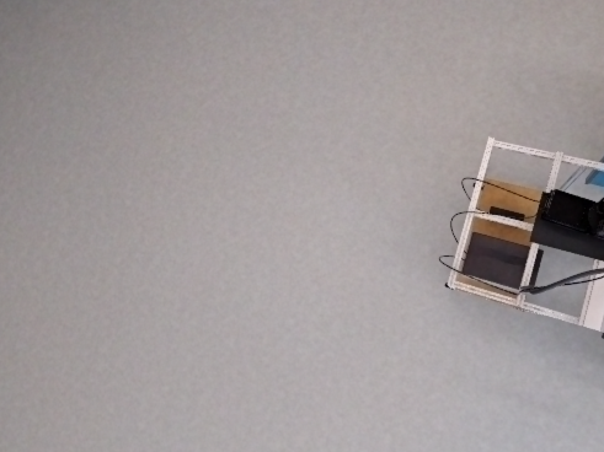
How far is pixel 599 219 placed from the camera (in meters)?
1.292

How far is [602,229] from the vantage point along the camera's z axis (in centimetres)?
124.6

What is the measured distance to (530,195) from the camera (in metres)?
1.957

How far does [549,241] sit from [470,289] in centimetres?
27.8

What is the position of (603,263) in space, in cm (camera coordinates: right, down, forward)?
(90.9, 11.1, 135.9)

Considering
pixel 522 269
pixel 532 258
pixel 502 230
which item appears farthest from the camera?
pixel 502 230

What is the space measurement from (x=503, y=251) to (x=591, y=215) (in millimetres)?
414

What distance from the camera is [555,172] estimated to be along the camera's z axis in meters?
1.444

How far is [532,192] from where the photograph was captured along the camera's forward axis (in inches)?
77.08

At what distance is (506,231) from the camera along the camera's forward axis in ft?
6.466

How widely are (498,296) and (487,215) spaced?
0.258 meters

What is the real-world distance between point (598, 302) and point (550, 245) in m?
0.208

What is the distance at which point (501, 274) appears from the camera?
5.509 feet

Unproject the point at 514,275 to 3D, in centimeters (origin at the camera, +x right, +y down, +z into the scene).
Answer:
(78.2, 17.7, 166.4)

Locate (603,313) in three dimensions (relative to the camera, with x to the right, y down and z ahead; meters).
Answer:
(0.894, 0.255, 1.342)

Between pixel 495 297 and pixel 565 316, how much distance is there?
8.07 inches

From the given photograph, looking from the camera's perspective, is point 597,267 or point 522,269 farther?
point 522,269

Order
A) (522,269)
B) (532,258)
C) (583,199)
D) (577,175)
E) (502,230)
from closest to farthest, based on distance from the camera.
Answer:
(583,199)
(532,258)
(577,175)
(522,269)
(502,230)

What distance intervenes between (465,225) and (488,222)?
1.862 feet

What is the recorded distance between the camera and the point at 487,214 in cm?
150.7

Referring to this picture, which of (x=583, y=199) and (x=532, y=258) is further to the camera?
(x=532, y=258)

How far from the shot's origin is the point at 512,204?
1.977m

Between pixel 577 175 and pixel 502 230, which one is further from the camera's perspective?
pixel 502 230
